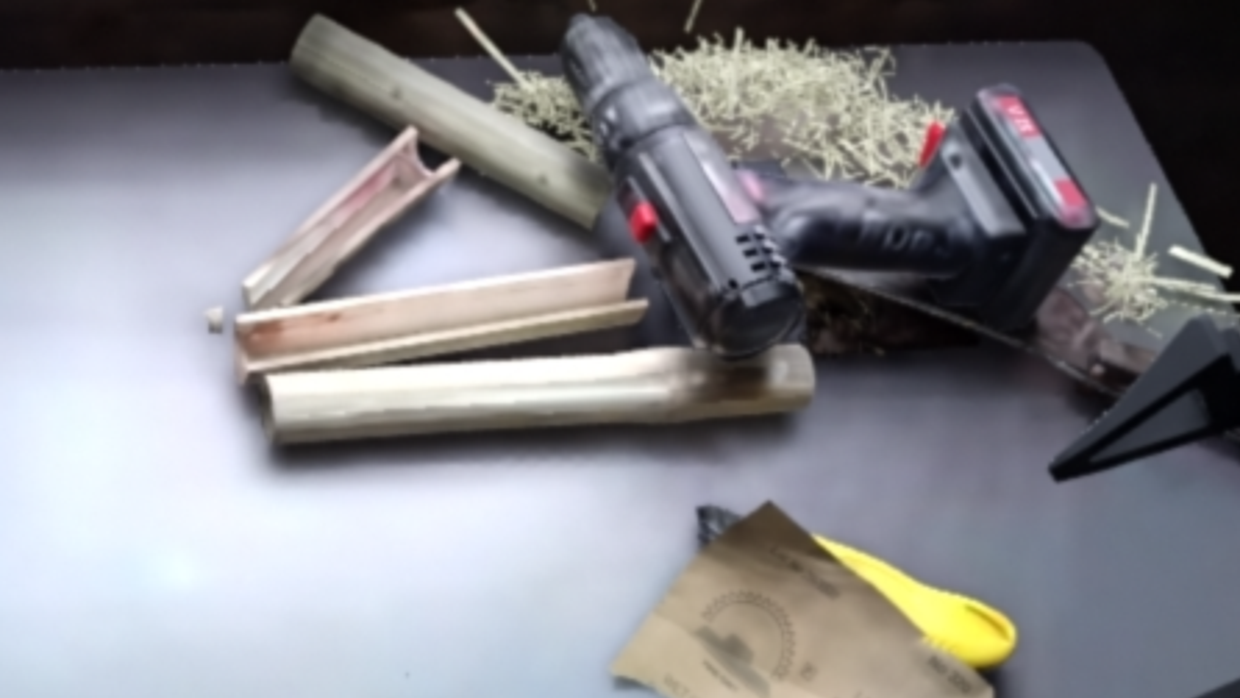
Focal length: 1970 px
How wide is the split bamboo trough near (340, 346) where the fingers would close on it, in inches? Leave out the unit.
1.2
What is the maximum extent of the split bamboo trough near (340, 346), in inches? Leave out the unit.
7.6
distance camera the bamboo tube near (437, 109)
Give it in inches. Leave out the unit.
38.0
